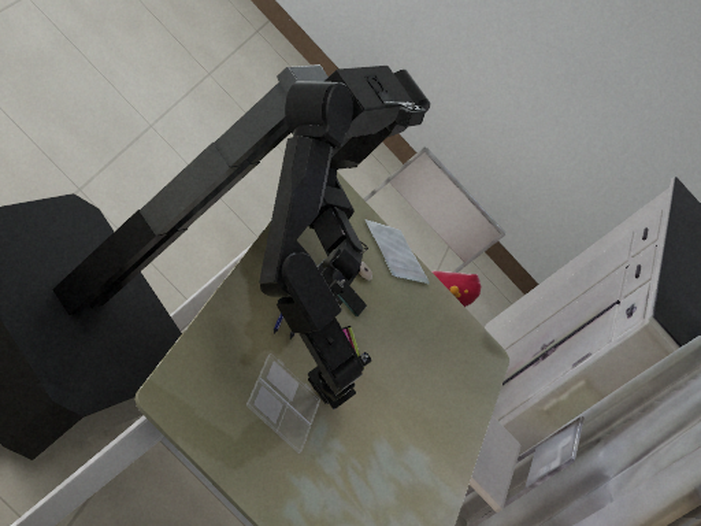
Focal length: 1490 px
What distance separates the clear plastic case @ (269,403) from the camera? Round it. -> 3.3 m.
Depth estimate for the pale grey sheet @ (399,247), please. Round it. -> 4.2 m.
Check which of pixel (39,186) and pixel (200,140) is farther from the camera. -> Pixel (200,140).
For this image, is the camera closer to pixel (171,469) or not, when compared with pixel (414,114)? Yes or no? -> No.
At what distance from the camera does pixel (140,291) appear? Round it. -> 4.1 m.
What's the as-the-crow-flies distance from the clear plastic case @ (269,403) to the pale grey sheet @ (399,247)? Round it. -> 1.0 m.
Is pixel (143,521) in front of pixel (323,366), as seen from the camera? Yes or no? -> No.
